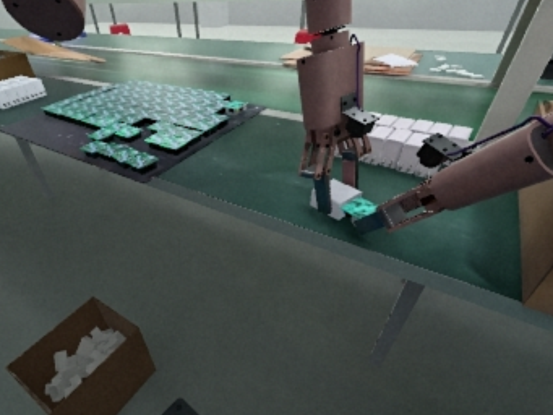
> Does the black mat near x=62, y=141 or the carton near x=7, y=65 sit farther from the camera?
The carton, I'd say.
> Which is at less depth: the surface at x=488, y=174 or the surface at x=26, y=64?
I'd say the surface at x=488, y=174.
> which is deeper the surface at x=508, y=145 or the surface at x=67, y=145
The surface at x=67, y=145, it's more distant.
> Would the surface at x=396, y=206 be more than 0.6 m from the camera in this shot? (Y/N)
N.
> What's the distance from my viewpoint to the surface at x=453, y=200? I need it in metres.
The camera is 0.332 m from the surface at x=453, y=200.
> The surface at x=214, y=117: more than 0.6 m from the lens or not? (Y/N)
Y.
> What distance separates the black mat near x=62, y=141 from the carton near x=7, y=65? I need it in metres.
Estimated: 0.697 m.
